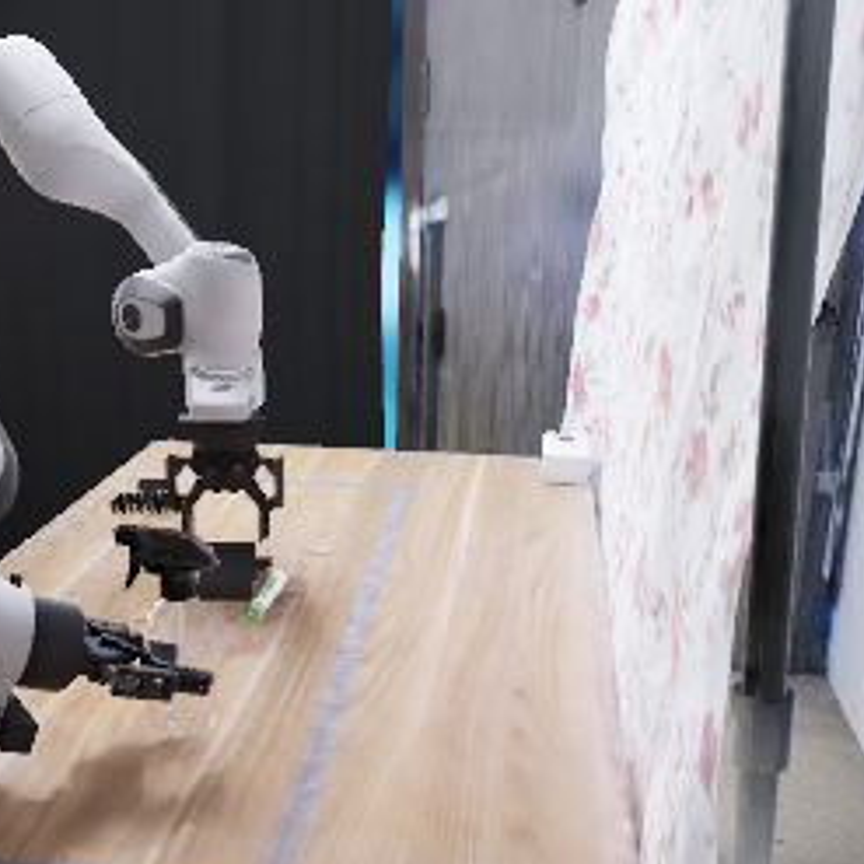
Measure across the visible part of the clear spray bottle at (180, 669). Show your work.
True size: about 12.0 cm
Opposite edges: (180, 601), (180, 738)
Size in the image = 738 - 601 = 137 px
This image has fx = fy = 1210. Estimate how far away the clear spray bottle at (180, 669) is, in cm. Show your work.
Depth = focal length * true size / size in the image = 1210 * 12.0 / 137 = 106.0 cm
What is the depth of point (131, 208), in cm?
145.6
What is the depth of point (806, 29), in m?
0.47
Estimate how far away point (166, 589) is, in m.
1.02
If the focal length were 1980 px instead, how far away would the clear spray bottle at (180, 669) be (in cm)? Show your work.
Depth = focal length * true size / size in the image = 1980 * 12.0 / 137 = 173.4 cm
